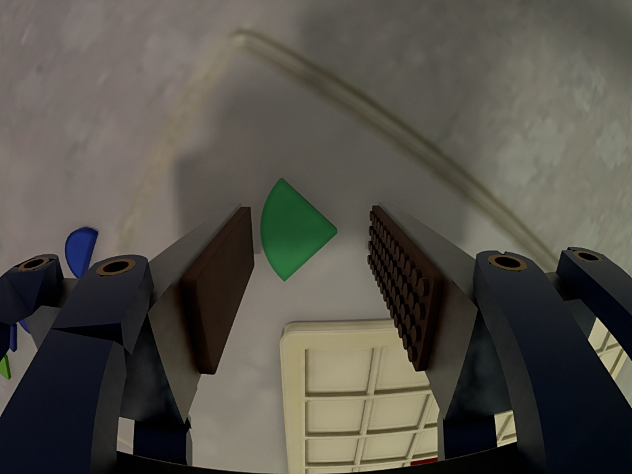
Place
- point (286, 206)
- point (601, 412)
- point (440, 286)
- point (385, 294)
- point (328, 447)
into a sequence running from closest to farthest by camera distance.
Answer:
point (601, 412) → point (440, 286) → point (385, 294) → point (286, 206) → point (328, 447)

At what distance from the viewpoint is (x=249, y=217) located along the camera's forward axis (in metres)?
0.096

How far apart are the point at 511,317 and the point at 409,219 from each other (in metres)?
0.054

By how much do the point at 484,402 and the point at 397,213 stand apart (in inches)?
2.11

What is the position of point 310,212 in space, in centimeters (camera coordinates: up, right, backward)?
(0.8, -0.2, -10.4)

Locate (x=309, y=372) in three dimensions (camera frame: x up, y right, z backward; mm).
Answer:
(-55, -3, -124)

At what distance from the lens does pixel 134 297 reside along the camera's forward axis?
32 millimetres

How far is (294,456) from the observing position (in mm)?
141

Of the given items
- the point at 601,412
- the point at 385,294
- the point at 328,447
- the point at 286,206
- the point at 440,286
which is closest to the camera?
the point at 601,412

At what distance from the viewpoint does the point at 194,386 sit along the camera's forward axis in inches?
2.01

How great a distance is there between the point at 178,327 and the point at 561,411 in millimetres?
50

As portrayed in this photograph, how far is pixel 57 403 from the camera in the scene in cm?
1.6

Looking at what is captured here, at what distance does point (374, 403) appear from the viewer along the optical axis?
0.131m

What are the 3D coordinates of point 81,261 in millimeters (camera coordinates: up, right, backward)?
(-10, -96, -108)

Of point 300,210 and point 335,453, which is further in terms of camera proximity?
point 335,453

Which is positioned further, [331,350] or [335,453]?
[335,453]

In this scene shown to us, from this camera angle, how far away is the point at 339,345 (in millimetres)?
117

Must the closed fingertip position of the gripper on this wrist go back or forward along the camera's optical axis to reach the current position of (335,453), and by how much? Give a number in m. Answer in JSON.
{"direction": "forward", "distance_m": 0.042}

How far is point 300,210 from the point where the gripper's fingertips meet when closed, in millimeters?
9

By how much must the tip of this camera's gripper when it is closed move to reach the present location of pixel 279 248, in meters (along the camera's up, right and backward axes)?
(-0.004, -0.010, -0.005)

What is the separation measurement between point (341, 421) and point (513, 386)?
13.5cm

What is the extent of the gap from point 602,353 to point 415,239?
0.580 feet

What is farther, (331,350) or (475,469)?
(331,350)

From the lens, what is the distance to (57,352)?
0.069 ft

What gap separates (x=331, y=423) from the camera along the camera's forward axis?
0.444 feet

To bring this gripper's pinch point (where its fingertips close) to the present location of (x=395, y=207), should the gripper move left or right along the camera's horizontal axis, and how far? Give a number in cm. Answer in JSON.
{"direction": "right", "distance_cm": 2.5}

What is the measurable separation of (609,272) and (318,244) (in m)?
0.085
